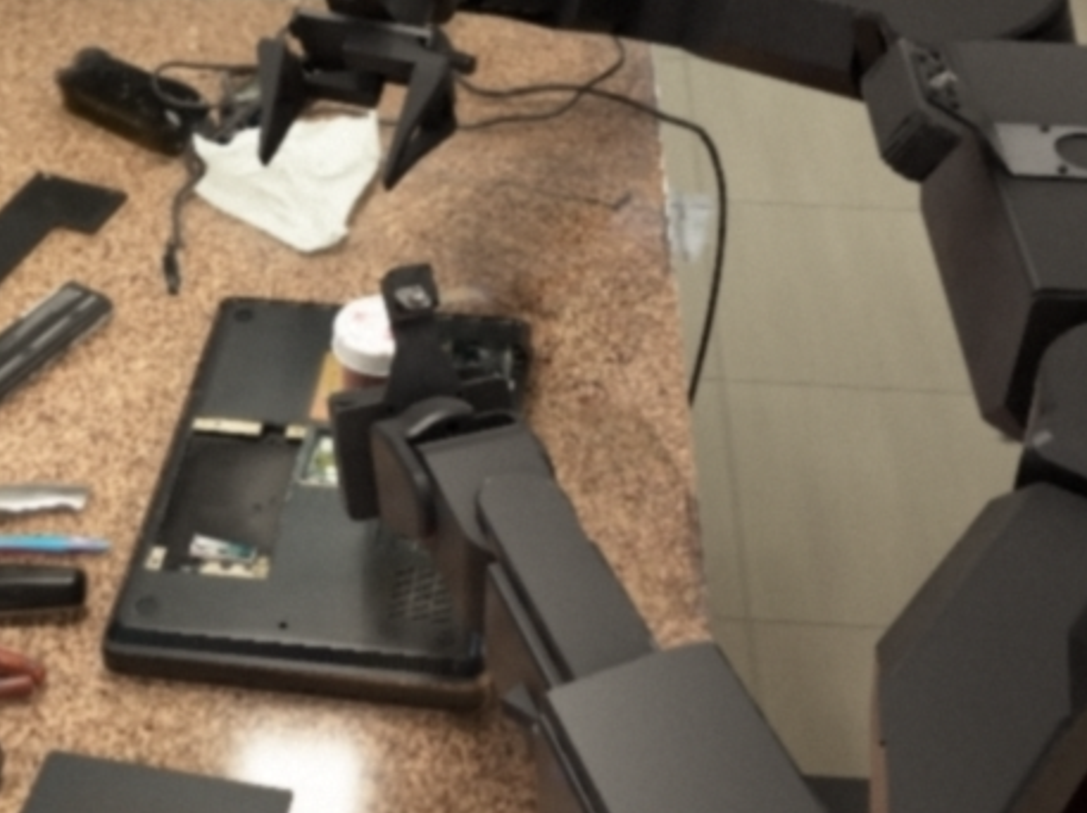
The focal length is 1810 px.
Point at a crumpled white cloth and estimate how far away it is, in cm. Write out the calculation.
Position in the image: (324, 160)
Edge pixels: (205, 199), (373, 176)
Size in the image = √((373 − 205)² + (199 − 176)²) = 170 px
Actual size ≈ 13.8 cm
Depth = focal length × actual size ÷ size in the image = 1810 × 13.8 ÷ 170 = 146.9 cm
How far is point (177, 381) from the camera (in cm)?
130.6
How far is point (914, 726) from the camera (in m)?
0.74
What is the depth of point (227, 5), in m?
1.75
